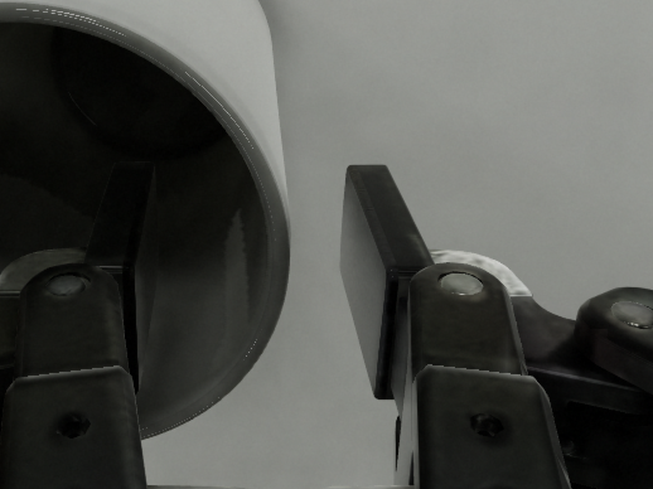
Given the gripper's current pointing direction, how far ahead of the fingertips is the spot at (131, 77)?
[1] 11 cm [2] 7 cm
[1] 11 cm
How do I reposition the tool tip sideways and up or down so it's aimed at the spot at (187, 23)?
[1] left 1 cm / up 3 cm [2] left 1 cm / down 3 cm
[1] left 1 cm / up 3 cm
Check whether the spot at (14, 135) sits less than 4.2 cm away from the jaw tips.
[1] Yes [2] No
[2] No
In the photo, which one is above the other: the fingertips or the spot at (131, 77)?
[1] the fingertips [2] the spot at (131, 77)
[2] the spot at (131, 77)
